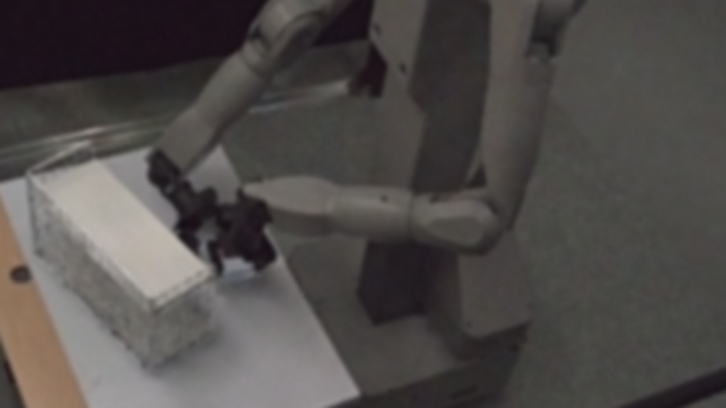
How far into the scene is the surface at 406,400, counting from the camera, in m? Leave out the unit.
2.93
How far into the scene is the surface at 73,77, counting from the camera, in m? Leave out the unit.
3.41
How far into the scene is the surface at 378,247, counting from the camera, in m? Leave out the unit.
2.83
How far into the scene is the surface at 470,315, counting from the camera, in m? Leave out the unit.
2.87
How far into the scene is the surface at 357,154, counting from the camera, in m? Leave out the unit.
3.75
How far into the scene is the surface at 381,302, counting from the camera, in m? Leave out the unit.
2.91
